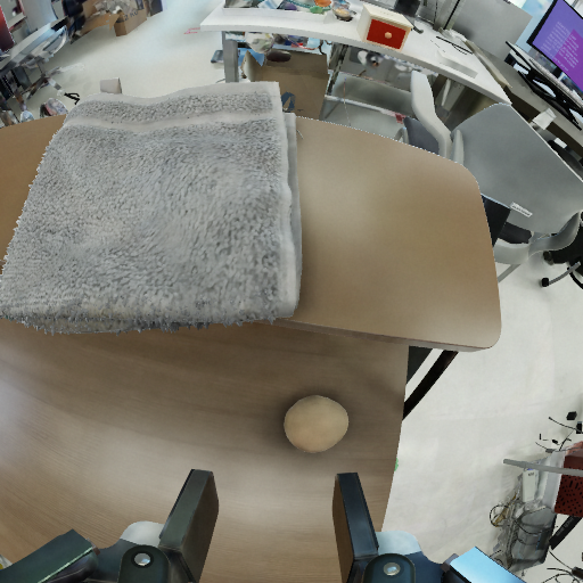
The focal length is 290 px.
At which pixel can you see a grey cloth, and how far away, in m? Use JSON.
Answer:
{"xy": [129, 212], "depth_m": 0.123}

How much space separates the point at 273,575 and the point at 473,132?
0.740 m

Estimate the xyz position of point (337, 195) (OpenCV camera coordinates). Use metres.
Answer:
(0.027, -0.056, 0.158)

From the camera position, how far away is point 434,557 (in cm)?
73.1

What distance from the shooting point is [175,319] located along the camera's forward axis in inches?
4.22

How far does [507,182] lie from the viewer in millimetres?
458

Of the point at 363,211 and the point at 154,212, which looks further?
the point at 363,211

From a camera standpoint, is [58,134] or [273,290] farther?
[58,134]

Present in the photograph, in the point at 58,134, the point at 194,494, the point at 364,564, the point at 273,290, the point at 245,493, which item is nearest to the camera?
the point at 364,564

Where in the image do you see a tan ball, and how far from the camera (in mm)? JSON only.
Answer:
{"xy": [322, 428], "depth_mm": 202}

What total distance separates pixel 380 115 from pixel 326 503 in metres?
1.817

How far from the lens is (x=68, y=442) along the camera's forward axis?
19.7 centimetres

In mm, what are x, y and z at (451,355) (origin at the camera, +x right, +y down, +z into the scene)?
(125, 50, 195)

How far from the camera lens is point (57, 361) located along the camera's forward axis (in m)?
0.221

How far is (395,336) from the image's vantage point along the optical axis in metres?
0.134

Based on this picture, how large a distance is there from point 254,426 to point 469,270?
0.687 ft

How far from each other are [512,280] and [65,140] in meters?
1.689

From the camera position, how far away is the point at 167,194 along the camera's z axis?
0.395 ft

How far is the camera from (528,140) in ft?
1.050
